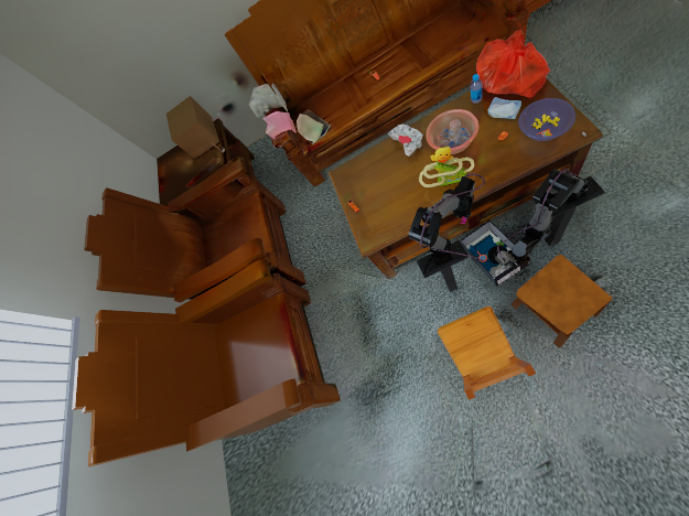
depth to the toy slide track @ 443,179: 1.57 m
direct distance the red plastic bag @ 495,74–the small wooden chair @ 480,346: 1.36 m
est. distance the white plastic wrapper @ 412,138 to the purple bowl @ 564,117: 0.72 m
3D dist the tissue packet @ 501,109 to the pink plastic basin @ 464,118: 0.18 m
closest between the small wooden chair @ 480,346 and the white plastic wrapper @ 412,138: the small wooden chair
